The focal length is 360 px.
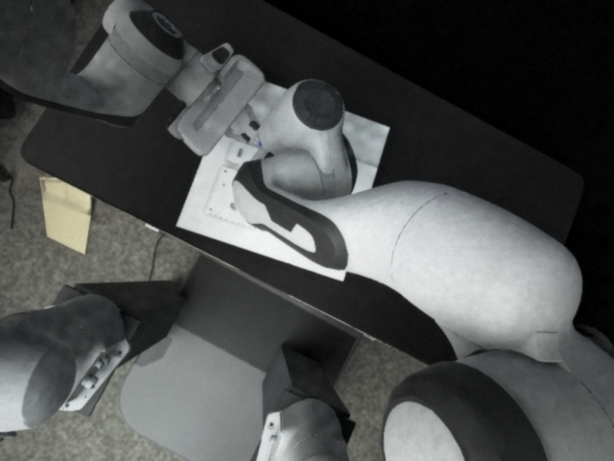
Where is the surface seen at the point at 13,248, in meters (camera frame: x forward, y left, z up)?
(1.471, 1.187, -0.072)

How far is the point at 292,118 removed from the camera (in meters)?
0.466

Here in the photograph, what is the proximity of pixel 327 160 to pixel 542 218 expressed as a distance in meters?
0.690

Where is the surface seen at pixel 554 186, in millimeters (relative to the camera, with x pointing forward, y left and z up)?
(913, -621, 110)

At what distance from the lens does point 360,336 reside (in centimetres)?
130.3

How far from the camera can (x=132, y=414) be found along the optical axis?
1182 millimetres

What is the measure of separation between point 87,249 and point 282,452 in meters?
1.250

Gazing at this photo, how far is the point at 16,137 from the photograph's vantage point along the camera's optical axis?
152.5cm

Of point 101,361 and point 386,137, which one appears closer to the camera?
point 101,361

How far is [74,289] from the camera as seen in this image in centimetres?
74.0

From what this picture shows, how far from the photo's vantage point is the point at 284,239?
436mm

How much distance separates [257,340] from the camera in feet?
4.127

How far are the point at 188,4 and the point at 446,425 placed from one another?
0.981 meters

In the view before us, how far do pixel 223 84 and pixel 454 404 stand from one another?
25.16 inches

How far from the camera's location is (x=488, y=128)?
0.911m

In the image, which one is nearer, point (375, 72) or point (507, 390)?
point (507, 390)

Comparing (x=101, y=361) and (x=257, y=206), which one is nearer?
(x=257, y=206)
